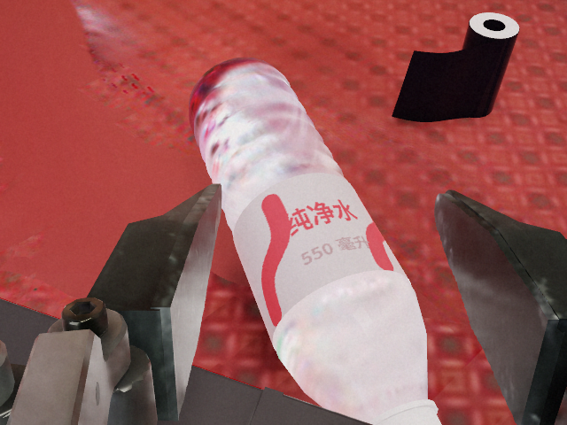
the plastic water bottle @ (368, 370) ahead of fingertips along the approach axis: 3.5cm.
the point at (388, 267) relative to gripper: 2.9cm right, 6.0cm down, 6.9cm forward.
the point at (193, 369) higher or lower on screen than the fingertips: Lower.
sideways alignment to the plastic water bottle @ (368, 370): 1.9cm right.
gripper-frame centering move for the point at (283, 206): 1.2cm left, 4.6cm down.
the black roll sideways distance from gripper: 10.1cm right.
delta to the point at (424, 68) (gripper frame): 6.8cm right, 1.2cm down, 21.2cm forward.
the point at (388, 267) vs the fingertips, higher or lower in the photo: Lower.
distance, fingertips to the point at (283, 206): 10.6cm.
